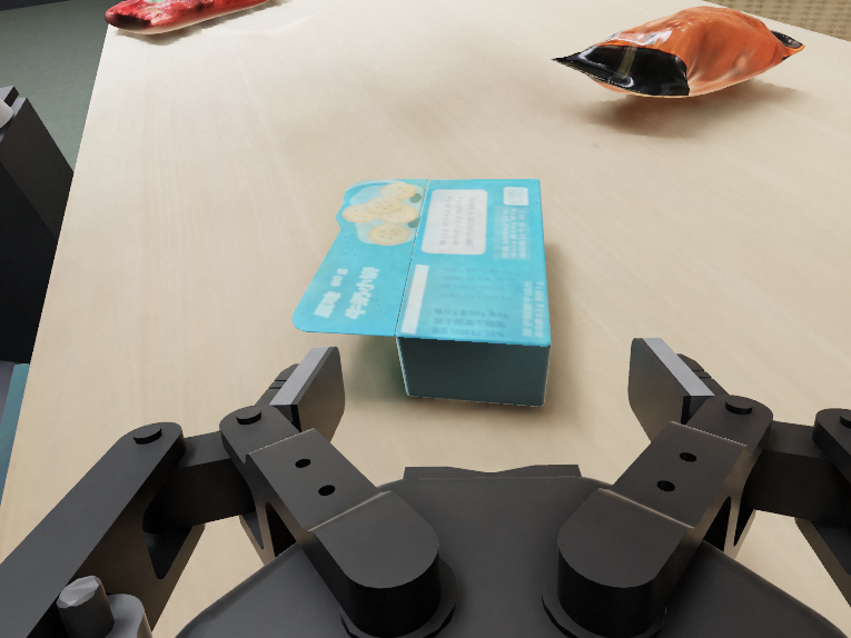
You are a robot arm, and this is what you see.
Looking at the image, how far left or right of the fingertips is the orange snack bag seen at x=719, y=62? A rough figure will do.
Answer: Right: 0.17 metres
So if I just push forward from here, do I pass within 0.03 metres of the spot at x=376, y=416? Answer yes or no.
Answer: No
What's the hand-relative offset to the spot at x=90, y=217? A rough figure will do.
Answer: Left: 0.26 metres; up: 0.01 metres; forward: 0.19 metres
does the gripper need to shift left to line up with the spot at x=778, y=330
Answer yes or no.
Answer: No
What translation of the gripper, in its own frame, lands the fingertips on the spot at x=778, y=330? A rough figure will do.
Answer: Right: 0.14 metres; down: 0.02 metres; forward: 0.08 metres
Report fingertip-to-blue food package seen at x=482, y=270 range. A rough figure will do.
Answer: About 0.07 metres
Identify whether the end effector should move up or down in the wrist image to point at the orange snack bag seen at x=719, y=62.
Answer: Up
